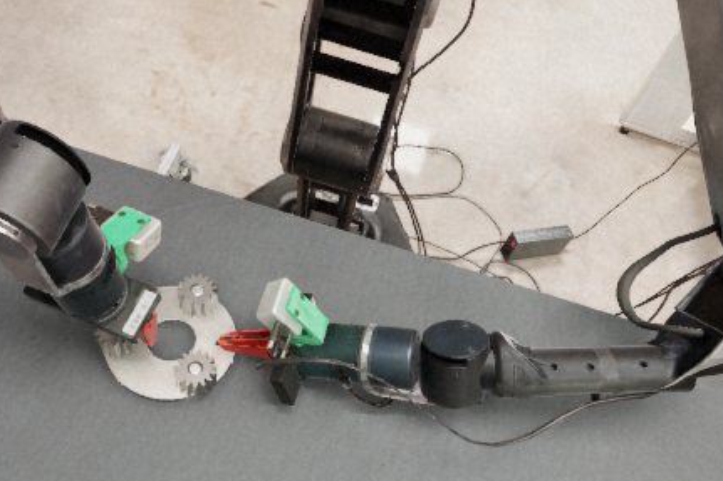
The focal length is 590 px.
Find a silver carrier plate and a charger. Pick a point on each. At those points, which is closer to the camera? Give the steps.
Silver carrier plate: pixel (136, 377), depth ≈ 60.0 cm
Charger: pixel (547, 242), depth ≈ 189.7 cm
Comparison: 60.0 < 189.7
Closer to the camera: silver carrier plate
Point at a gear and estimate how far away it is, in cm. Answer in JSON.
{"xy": [202, 305], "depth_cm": 63.3}
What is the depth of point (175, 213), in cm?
72.5
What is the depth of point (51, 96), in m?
2.061
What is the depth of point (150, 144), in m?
2.002
